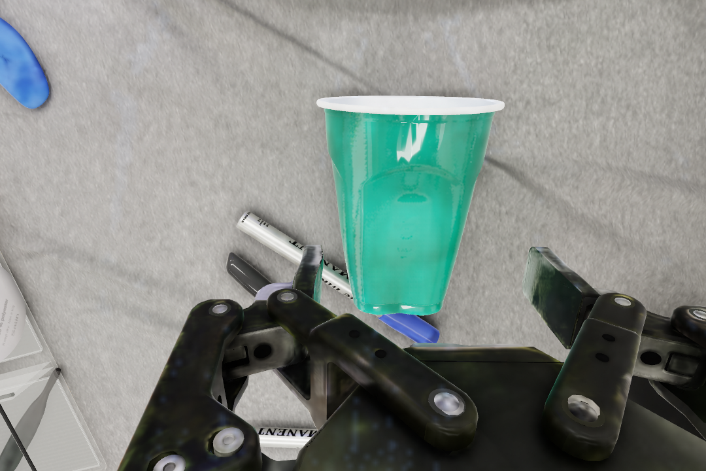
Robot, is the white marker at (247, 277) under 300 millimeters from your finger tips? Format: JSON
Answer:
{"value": true}
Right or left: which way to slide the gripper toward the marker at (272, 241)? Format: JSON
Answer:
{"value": "left"}
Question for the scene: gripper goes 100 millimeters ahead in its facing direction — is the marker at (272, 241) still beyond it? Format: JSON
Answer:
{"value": false}
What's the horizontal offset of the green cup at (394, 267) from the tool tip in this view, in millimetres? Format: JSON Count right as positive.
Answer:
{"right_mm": -5}
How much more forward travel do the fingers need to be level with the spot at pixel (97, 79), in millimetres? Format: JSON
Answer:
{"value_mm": 116}
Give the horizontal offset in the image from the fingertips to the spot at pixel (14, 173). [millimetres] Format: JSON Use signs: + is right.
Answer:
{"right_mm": -263}
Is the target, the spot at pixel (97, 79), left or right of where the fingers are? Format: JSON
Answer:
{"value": "left"}
